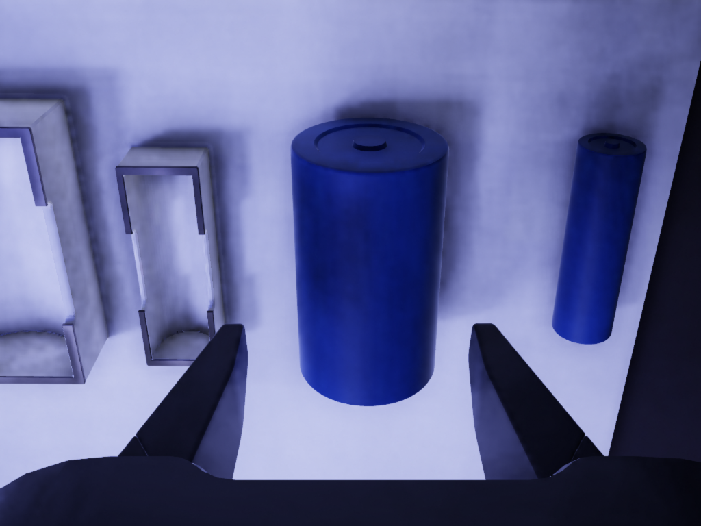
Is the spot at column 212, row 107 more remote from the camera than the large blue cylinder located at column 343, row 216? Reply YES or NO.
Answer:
YES
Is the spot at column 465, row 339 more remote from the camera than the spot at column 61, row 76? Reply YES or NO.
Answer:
YES
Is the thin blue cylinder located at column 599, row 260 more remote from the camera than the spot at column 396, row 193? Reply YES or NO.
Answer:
YES
